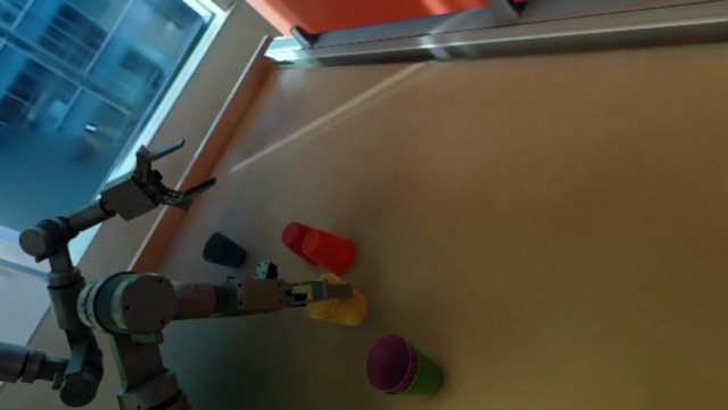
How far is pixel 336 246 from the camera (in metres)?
0.928

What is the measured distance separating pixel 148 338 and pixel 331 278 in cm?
37.0

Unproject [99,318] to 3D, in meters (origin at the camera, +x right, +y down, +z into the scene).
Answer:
(-0.263, 0.113, 0.481)

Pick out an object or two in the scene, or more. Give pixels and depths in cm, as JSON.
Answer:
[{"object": "purple plastic cup", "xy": [391, 363], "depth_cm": 71.1}, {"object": "blue plastic cup", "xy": [228, 257], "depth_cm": 117.3}, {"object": "green plastic cup", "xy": [428, 380], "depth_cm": 66.9}, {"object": "red plastic cup", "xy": [337, 255], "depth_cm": 93.0}]

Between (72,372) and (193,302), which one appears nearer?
(193,302)

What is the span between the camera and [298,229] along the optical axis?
972 millimetres

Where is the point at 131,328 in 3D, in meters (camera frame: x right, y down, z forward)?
(-0.220, 0.117, 0.456)

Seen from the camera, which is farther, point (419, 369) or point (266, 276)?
point (266, 276)

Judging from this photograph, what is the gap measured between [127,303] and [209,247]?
77.2 cm

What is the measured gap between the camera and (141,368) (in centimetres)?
50.8

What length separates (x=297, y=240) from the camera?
3.181 feet

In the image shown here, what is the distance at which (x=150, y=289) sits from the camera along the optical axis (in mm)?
475

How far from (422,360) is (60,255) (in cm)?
80.4

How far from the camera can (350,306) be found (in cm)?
78.6

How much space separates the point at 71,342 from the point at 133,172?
1.383 ft

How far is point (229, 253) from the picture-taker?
1171 millimetres

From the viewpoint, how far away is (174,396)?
1.696 ft

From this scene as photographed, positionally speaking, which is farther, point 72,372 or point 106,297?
point 72,372
